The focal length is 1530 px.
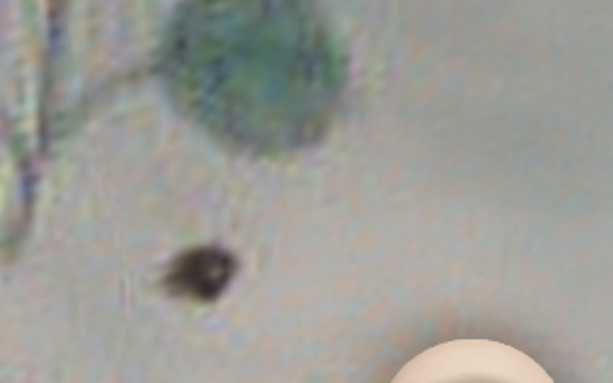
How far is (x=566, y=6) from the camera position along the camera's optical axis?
176 mm

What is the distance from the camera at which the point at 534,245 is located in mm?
185

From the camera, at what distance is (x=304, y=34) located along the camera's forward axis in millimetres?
178

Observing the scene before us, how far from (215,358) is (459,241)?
34 millimetres

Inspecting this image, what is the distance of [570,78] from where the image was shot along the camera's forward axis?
178mm

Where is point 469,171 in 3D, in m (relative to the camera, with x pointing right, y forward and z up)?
(0.019, 0.183, 0.002)

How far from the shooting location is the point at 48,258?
18.8cm

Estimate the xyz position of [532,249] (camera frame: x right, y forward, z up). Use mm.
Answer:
(28, 185, -7)

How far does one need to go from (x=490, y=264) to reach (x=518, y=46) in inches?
1.07

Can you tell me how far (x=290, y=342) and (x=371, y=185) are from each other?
0.023 m

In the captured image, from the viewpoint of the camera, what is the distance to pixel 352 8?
6.98 inches

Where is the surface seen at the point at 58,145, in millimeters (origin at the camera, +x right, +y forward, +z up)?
(-30, 184, 5)

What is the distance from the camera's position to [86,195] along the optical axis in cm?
18.6

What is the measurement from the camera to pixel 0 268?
189 mm

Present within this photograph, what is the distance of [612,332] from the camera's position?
18.8cm
